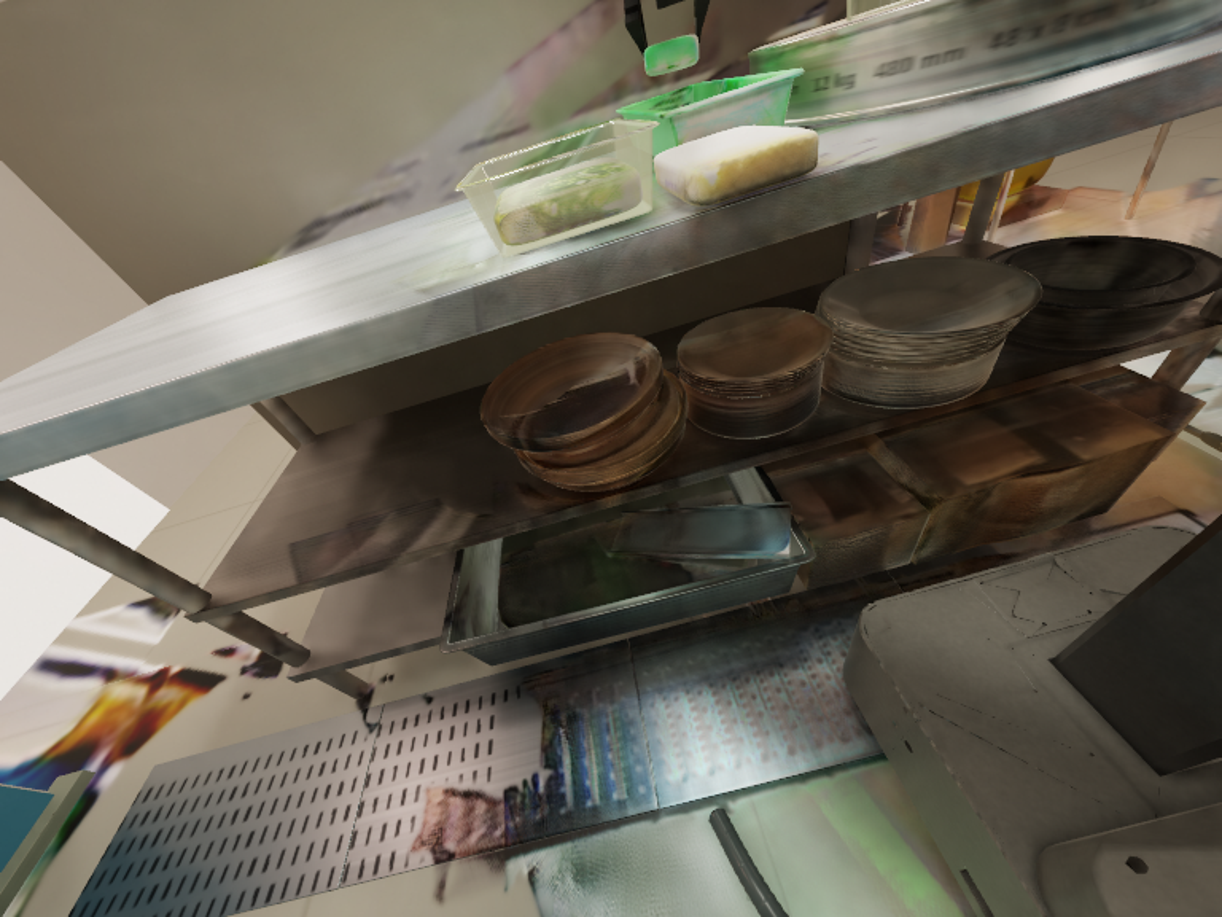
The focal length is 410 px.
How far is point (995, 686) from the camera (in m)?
0.513
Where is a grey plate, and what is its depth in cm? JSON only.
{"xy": [1009, 292], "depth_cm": 54.6}
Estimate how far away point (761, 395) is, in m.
0.576
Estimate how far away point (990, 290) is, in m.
0.569
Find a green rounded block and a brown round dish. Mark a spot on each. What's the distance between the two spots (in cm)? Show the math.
Green rounded block: pixel (681, 50), depth ≈ 56.9 cm
Brown round dish: pixel (552, 389), depth ≈ 69.5 cm
Difference in the image plane ≈ 49.1 cm
Depth difference = 69.5 - 56.9 = 12.6 cm
Total distance = sqrt(difference in the image plane^2 + depth difference^2) = sqrt(49.1^2 + 12.6^2) = 50.7 cm
